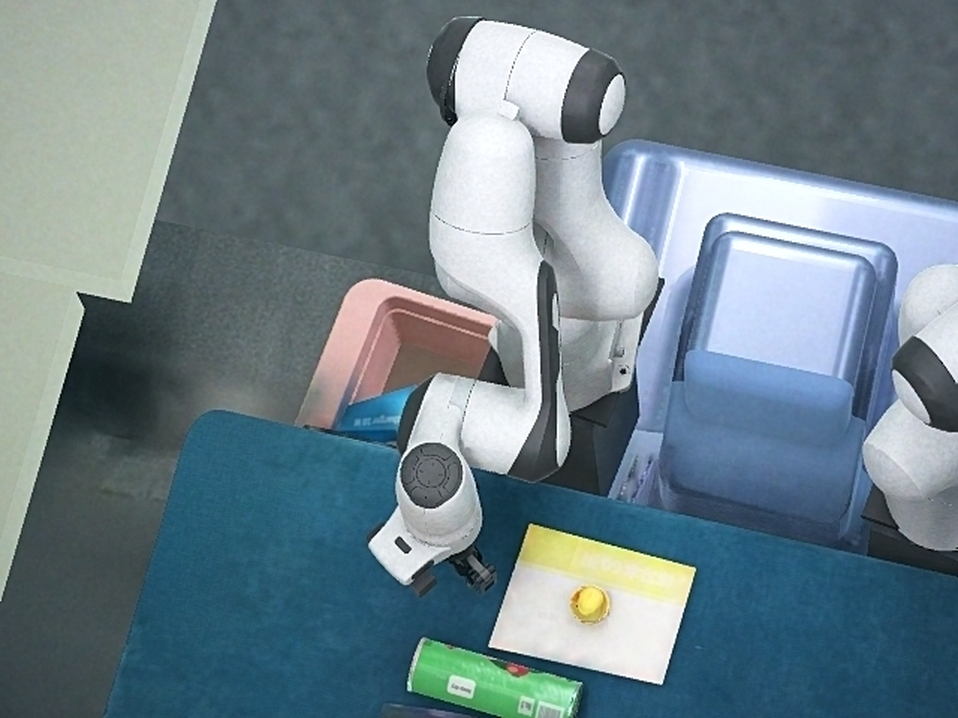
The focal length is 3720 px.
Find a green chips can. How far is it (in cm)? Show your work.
Location: (472, 669)
Edge pixels: (416, 664), (577, 710)
Span in the image = √((577 - 416)² + (710 - 664)²) = 167 px
Physical span ≈ 20.0 cm
Depth = focal length · physical span / span in the image = 3720 · 20.0 / 167 = 445.5 cm
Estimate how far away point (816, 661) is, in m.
4.449
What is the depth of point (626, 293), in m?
4.219
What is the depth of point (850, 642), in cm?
445.4
